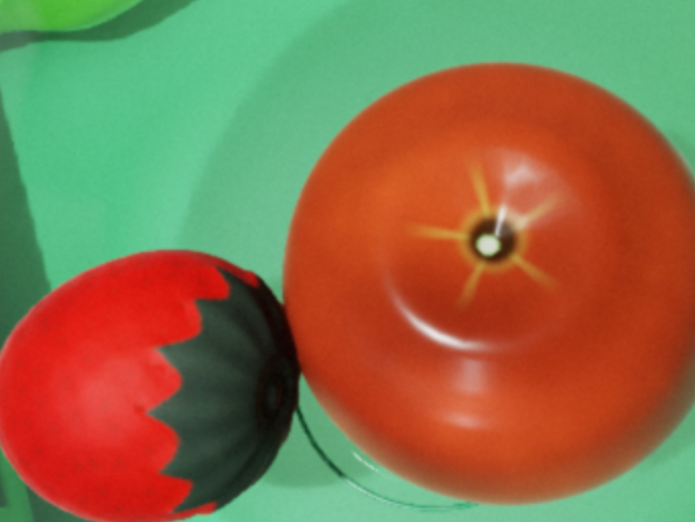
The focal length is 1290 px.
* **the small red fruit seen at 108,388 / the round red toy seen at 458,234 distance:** 5.5 centimetres
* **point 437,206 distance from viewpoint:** 19.0 centimetres
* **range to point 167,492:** 19.0 centimetres
